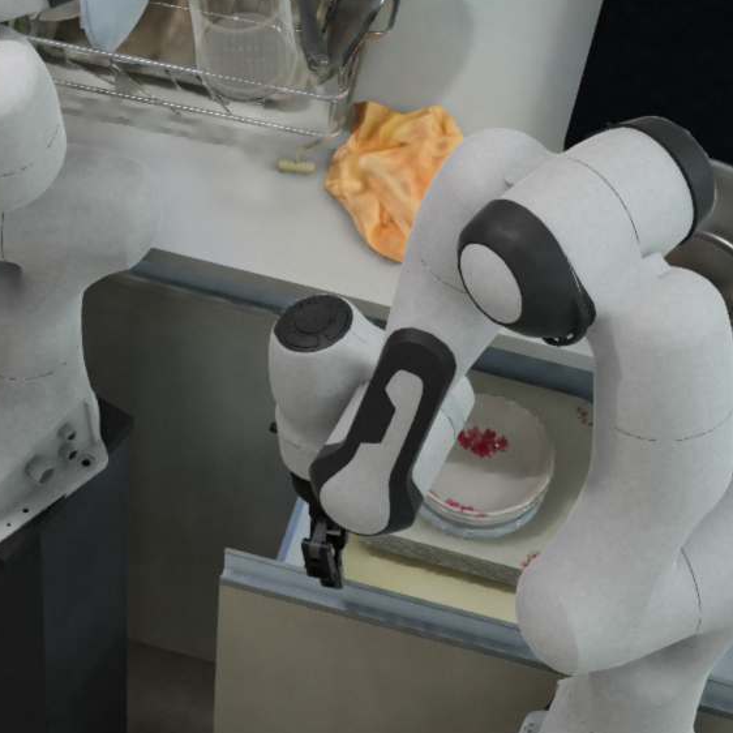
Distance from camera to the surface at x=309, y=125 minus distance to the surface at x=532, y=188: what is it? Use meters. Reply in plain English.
Approximately 0.91m.

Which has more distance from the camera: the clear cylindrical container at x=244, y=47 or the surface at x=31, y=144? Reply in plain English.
That's the clear cylindrical container at x=244, y=47.

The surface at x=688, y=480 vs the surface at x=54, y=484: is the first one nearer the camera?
Yes.

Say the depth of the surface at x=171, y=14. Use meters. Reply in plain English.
I'd say 3.37m.

